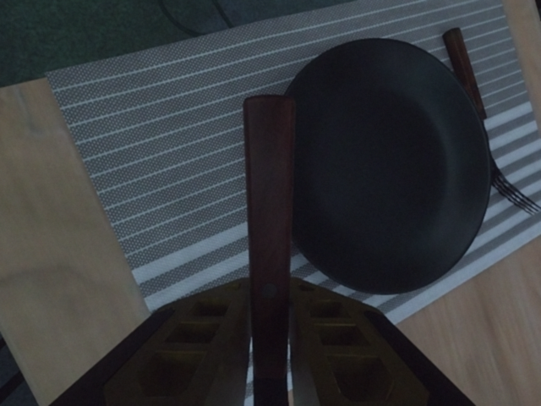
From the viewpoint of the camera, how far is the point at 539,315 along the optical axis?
24.4 centimetres

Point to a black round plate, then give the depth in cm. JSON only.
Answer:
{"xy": [363, 157], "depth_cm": 18.4}

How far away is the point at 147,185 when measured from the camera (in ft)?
0.518

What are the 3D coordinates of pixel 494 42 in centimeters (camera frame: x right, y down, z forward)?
(25.1, -17.9, 23.0)

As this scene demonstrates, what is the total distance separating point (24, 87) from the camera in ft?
0.475

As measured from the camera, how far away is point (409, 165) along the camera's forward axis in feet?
0.632

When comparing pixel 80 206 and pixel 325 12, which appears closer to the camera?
pixel 80 206

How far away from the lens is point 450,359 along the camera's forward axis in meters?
0.217

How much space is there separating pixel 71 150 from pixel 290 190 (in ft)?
0.581

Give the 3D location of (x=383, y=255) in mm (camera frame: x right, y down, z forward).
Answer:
(100, 46, 182)

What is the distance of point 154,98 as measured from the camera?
159mm

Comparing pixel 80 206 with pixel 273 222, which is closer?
pixel 273 222

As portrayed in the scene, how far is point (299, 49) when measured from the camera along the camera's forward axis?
184 millimetres

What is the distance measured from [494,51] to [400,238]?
245 millimetres

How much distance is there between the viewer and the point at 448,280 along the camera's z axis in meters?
0.215

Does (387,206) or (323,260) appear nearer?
(323,260)

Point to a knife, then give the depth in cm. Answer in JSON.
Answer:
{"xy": [270, 259], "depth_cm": 6.7}

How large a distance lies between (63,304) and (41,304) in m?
0.013

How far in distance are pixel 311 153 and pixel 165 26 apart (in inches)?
35.09
